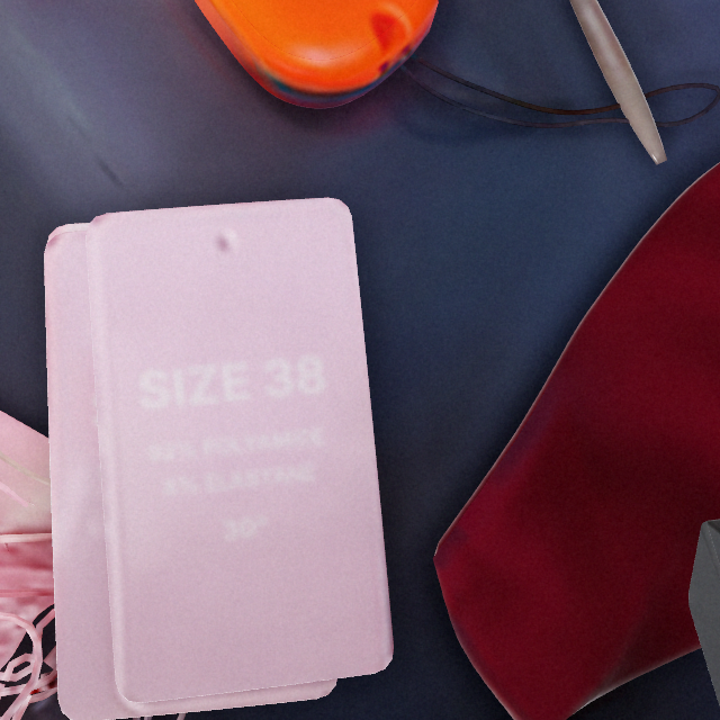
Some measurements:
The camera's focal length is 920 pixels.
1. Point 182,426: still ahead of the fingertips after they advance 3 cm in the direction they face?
yes
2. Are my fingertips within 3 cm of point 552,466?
no
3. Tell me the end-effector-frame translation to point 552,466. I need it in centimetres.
right: 4.4 cm / down: 2.9 cm / forward: 6.2 cm
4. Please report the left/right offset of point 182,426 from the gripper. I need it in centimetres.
left: 2.7 cm
